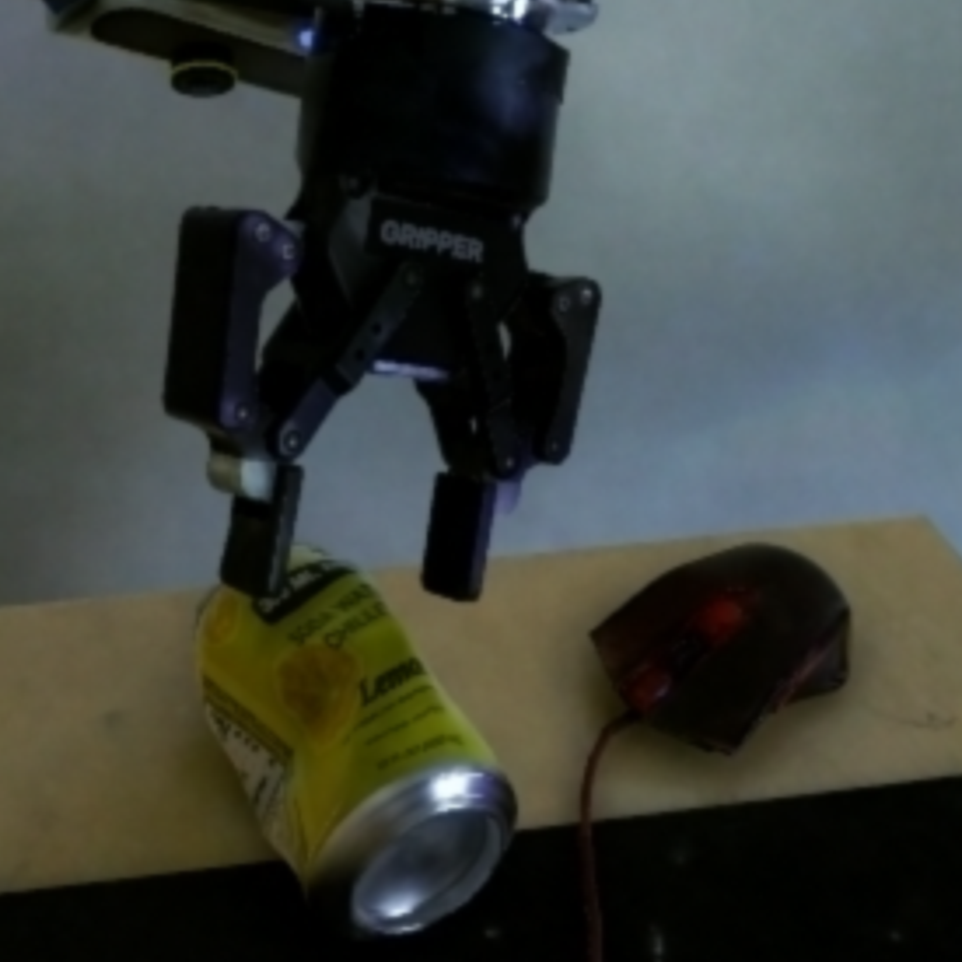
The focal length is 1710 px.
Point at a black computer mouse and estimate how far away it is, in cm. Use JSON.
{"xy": [764, 610], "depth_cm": 61.0}
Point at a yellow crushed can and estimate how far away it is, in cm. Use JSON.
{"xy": [292, 722], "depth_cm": 51.5}
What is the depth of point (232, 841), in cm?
52.4
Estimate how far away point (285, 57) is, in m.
0.540
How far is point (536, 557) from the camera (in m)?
0.665
